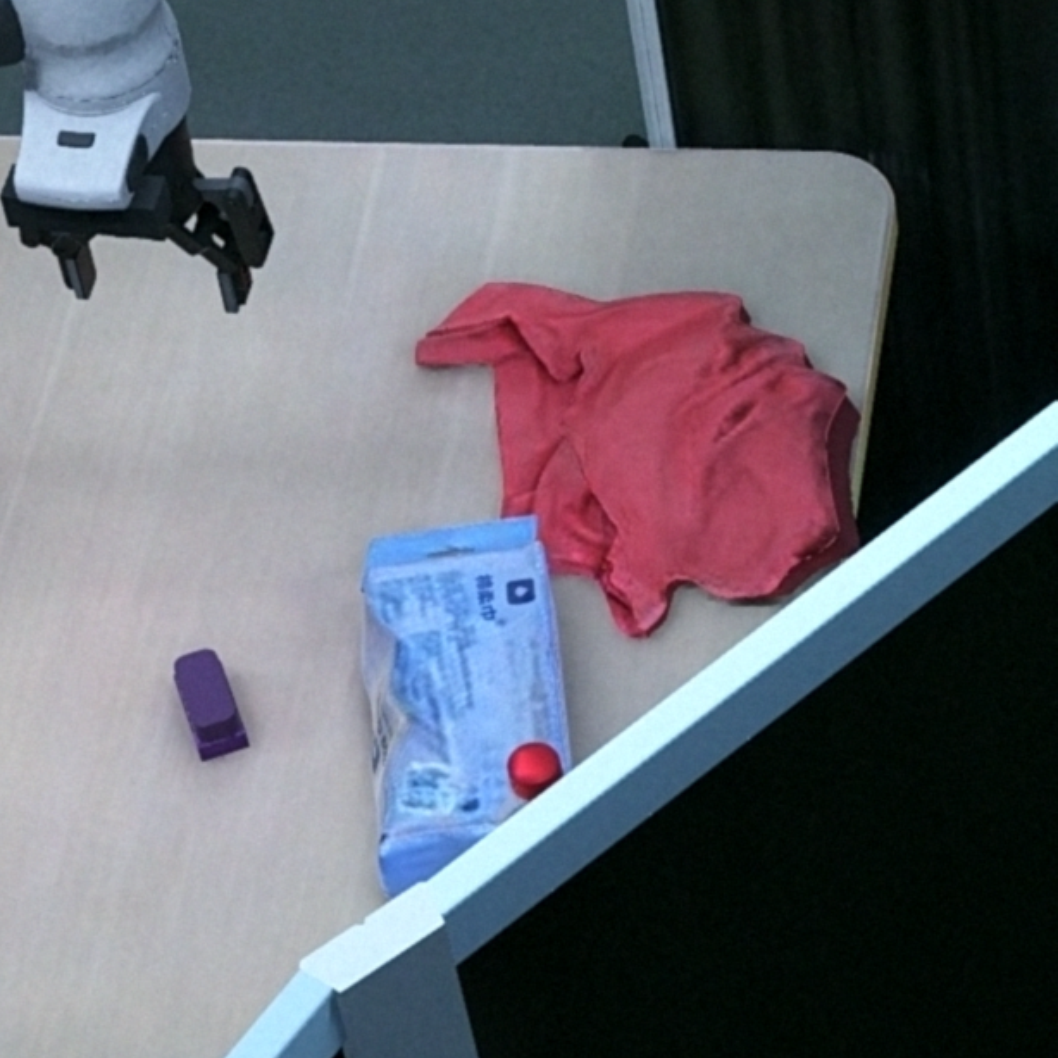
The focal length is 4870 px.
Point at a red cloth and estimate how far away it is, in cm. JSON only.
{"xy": [622, 429], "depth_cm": 305.9}
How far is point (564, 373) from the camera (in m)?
3.140
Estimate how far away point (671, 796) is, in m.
1.586
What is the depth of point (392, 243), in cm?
327.3
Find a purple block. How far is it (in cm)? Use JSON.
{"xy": [214, 724], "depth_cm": 299.8}
